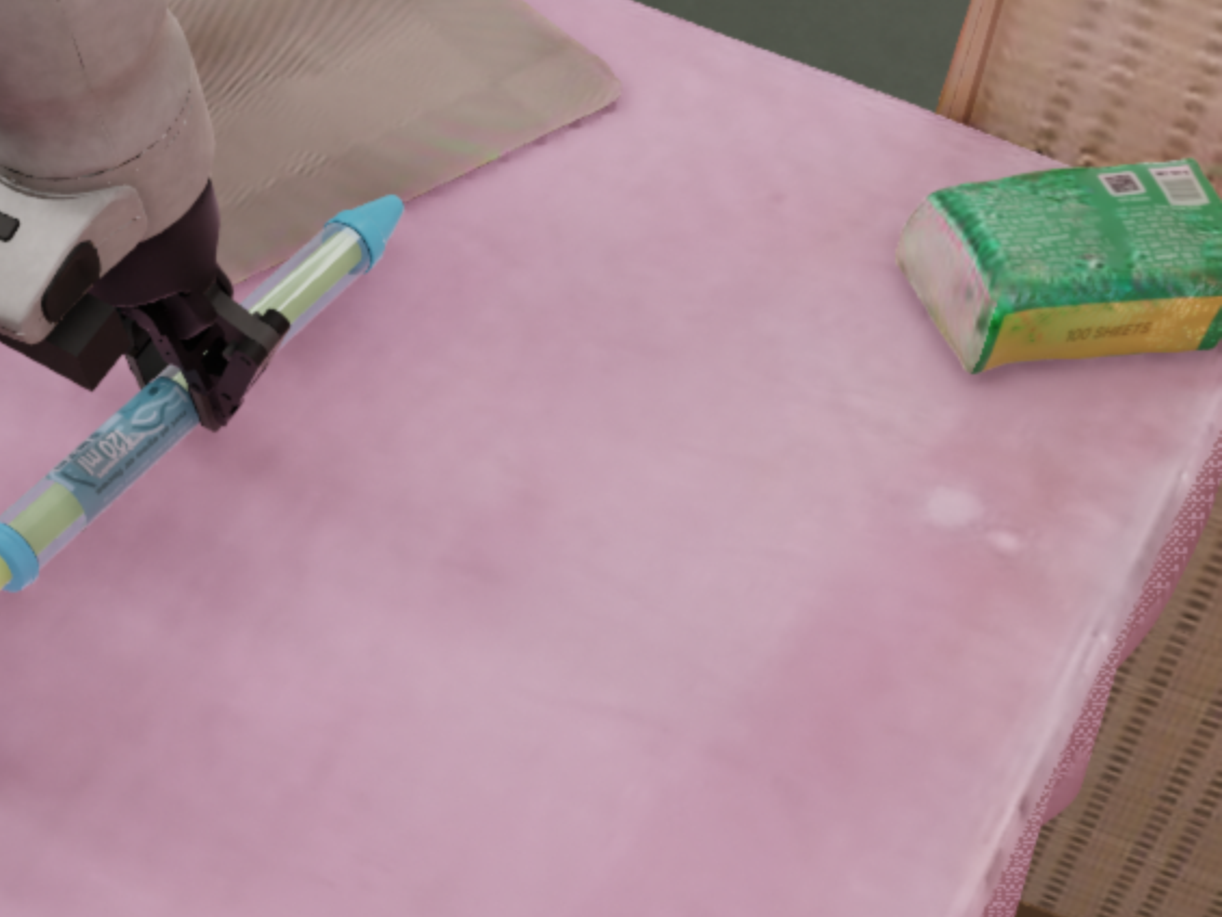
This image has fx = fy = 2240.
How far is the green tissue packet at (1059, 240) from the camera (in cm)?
115.5
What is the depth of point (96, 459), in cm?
97.6
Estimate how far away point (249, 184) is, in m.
1.18
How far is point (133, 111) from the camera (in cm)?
80.2
